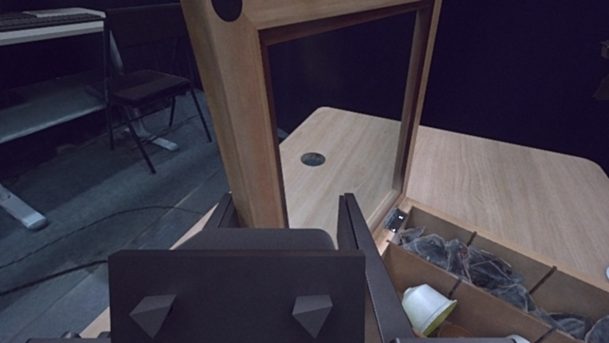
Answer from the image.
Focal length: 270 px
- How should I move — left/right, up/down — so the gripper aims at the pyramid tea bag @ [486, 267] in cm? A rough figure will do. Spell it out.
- Right eighteen centimetres and down twelve centimetres.
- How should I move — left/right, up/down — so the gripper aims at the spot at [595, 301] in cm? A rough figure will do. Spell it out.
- Right twenty-eight centimetres and down fourteen centimetres.
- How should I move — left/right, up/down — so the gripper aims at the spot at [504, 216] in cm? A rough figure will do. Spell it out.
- Right thirty-one centimetres and down seventeen centimetres.
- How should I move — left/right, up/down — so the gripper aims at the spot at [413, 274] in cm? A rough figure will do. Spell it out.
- Right twelve centimetres and down fourteen centimetres.
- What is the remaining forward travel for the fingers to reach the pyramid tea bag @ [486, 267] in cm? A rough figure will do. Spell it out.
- Nine centimetres.
